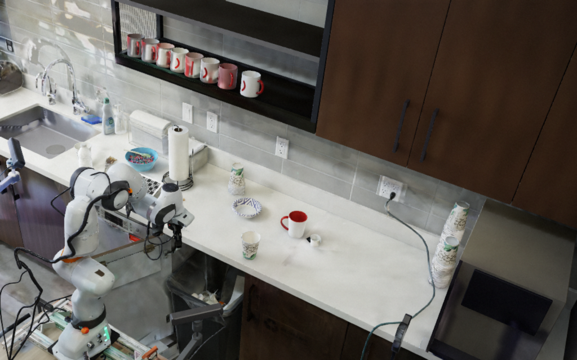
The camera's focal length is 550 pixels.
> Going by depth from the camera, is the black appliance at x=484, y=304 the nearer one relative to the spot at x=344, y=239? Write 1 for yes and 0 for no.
1
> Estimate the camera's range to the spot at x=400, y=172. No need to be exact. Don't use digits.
Two hundred fifty-seven centimetres.
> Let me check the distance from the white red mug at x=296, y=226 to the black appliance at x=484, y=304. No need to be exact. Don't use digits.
Ninety-four centimetres.
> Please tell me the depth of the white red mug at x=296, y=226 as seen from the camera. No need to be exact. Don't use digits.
Two hundred sixty-one centimetres.
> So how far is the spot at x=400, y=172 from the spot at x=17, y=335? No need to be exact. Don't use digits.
One hundred seventy-six centimetres.
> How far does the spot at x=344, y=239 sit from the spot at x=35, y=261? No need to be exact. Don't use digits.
Two hundred ten centimetres.
